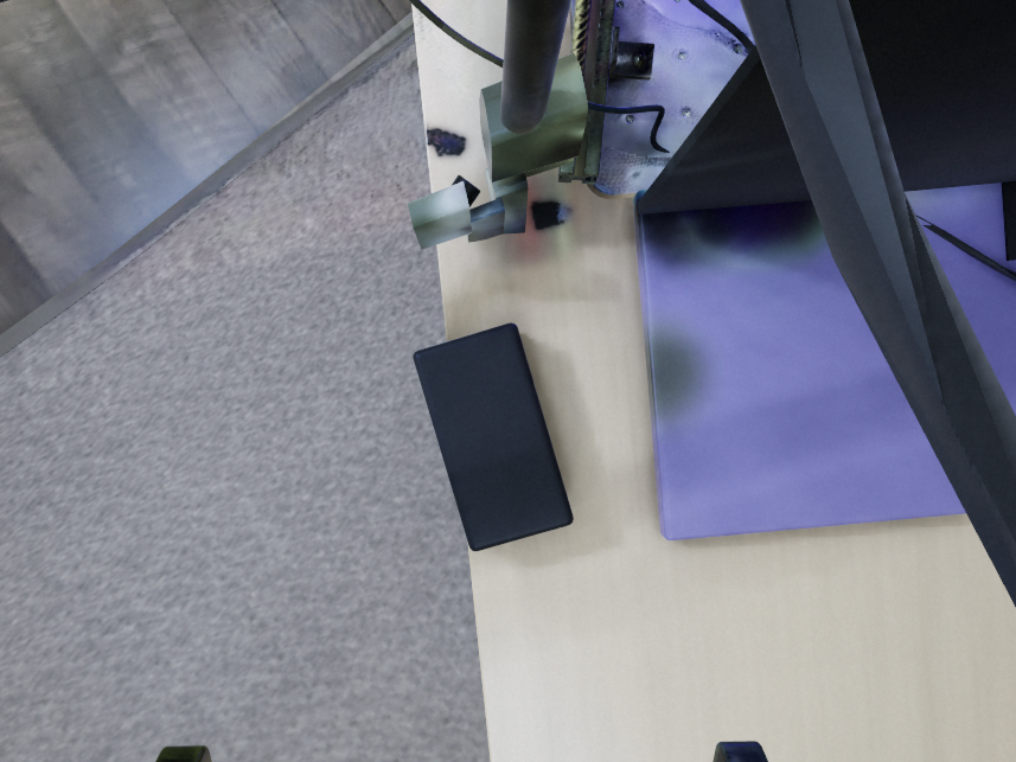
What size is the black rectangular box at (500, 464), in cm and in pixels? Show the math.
Physical span ≈ 14.4 cm
Edges: (463, 336), (522, 538)
Span in the image = sqrt((522 - 463)^2 + (538 - 336)^2) = 210 px
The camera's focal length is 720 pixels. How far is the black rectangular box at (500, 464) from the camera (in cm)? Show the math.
Distance = focal length * physical span / span in the image = 720 * 14.4 / 210 = 49.4 cm
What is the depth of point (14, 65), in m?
1.263
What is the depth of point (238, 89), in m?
1.260
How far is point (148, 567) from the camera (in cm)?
130.1
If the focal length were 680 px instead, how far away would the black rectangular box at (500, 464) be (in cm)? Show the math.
Distance = focal length * physical span / span in the image = 680 * 14.4 / 210 = 46.6 cm
